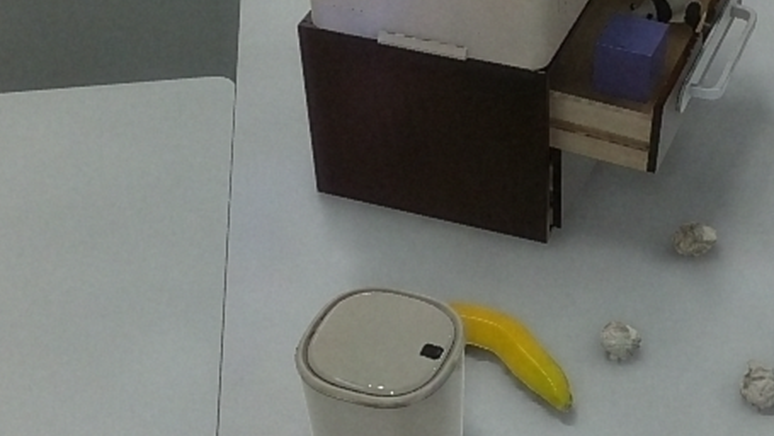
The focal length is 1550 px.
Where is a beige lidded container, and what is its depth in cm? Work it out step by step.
Location: (397, 380)
Endpoints: (302, 392), (462, 397)
Span in pixels = √((462 − 302)² + (397 − 392)²) = 160 px
Actual span ≈ 13.5 cm
Depth = focal length × actual span ÷ span in pixels = 1550 × 13.5 ÷ 160 = 130.8 cm
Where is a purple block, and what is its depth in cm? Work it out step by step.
Location: (628, 67)
Endpoints: (620, 96), (638, 17)
Span in pixels = √((638 − 620)² + (96 − 17)²) = 81 px
Actual span ≈ 8.3 cm
Depth = focal length × actual span ÷ span in pixels = 1550 × 8.3 ÷ 81 = 158.8 cm
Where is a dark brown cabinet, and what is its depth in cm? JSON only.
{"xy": [499, 135], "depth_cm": 152.2}
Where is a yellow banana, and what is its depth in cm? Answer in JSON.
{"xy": [536, 363], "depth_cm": 141.0}
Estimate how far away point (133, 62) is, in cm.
247.2
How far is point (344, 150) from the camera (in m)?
1.611
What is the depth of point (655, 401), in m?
1.417
